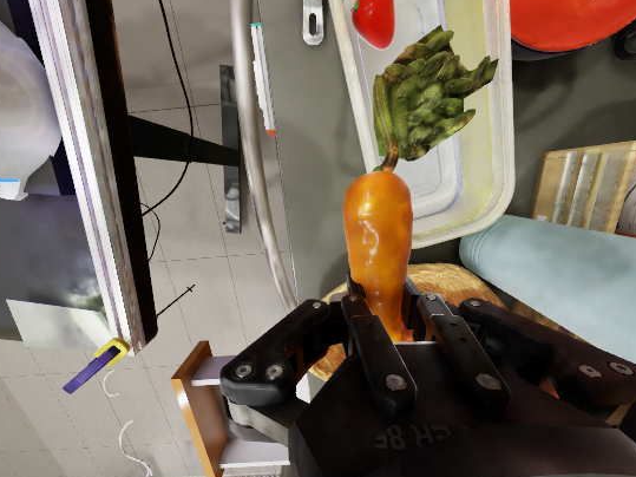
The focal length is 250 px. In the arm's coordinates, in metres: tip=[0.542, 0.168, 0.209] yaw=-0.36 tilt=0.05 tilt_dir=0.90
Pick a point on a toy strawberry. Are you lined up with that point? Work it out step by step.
Toy strawberry: pixel (373, 25)
Where the gripper would land: (351, 238)
Error right in the image ≈ 0.010 m
Error up in the image ≈ 0.183 m
Image right, in the arm's axes = (cos(yaw), sin(yaw)) = (cos(-0.36), sin(-0.36)) = (0.936, -0.352)
Image up, in the arm's axes = (-sin(yaw), cos(yaw)) = (0.352, 0.936)
Move = error right × image right + error up × image up = 0.010 × (0.936, -0.352) + 0.183 × (0.352, 0.936) = (0.074, 0.168) m
Target = tip + move = (0.542, 0.168) + (0.074, 0.168) = (0.616, 0.336) m
Distance to move = √(0.074² + 0.168²) = 0.184 m
Lined up (within 0.02 m)? 0.184 ≥ 0.02, so no
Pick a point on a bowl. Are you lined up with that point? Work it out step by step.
Bowl: pixel (516, 52)
Where the gripper would land: (351, 238)
Error right in the image ≈ 0.129 m
Error up in the image ≈ 0.162 m
Image right, in the arm's axes = (cos(yaw), sin(yaw)) = (cos(-0.36), sin(-0.36)) = (0.936, -0.352)
Image up, in the arm's axes = (-sin(yaw), cos(yaw)) = (0.352, 0.936)
Move = error right × image right + error up × image up = 0.129 × (0.936, -0.352) + 0.162 × (0.352, 0.936) = (0.178, 0.106) m
Target = tip + move = (0.542, 0.168) + (0.178, 0.106) = (0.720, 0.274) m
Distance to move = √(0.178² + 0.106²) = 0.207 m
Lined up (within 0.02 m)? 0.207 ≥ 0.02, so no
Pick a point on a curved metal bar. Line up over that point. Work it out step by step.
Curved metal bar: pixel (244, 1)
Where the gripper would land: (351, 238)
Error right in the image ≈ -0.118 m
Error up in the image ≈ 0.255 m
Image right, in the arm's axes = (cos(yaw), sin(yaw)) = (cos(-0.36), sin(-0.36)) = (0.936, -0.352)
Image up, in the arm's axes = (-sin(yaw), cos(yaw)) = (0.352, 0.936)
Move = error right × image right + error up × image up = -0.118 × (0.936, -0.352) + 0.255 × (0.352, 0.936) = (-0.021, 0.280) m
Target = tip + move = (0.542, 0.168) + (-0.021, 0.280) = (0.521, 0.448) m
Distance to move = √((-0.021)² + 0.280²) = 0.281 m
Lined up to begin with (within 0.02 m)? 0.281 ≥ 0.02, so no
